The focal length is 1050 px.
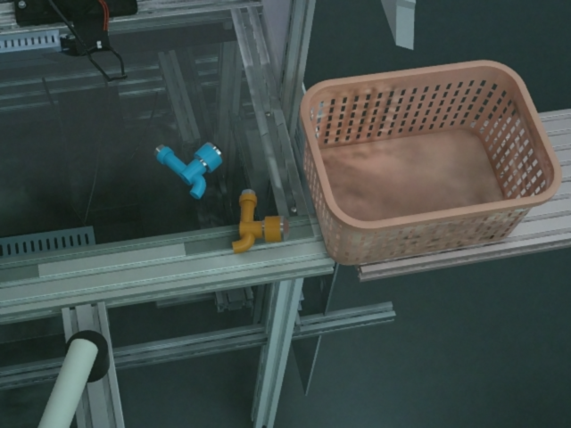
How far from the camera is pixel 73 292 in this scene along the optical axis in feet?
4.890

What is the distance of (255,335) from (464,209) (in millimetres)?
568

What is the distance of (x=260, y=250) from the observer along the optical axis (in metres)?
1.547

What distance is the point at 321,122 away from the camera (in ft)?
5.222

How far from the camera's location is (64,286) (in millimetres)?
1487

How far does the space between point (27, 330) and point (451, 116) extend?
2.531ft

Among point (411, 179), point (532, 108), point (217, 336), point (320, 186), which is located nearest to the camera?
point (320, 186)

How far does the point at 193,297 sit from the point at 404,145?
425 millimetres

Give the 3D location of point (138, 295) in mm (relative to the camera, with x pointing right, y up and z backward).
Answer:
(-208, -116, -1497)

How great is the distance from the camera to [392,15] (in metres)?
1.354

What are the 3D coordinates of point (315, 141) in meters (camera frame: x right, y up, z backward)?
(0.042, 0.101, -1.465)

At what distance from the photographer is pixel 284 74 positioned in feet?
5.333

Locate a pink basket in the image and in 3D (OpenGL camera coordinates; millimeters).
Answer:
[423,182], at (213, 49, -1632)

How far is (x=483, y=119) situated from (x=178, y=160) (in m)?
0.482

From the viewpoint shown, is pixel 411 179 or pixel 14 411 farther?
pixel 14 411

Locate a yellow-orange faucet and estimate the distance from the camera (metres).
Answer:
[261,229], 1.523 metres

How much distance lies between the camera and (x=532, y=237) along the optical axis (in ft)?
5.267

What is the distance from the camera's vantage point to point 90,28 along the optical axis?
1746 mm

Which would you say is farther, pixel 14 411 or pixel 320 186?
pixel 14 411

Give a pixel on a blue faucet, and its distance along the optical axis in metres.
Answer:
[212, 152], 1.578 metres
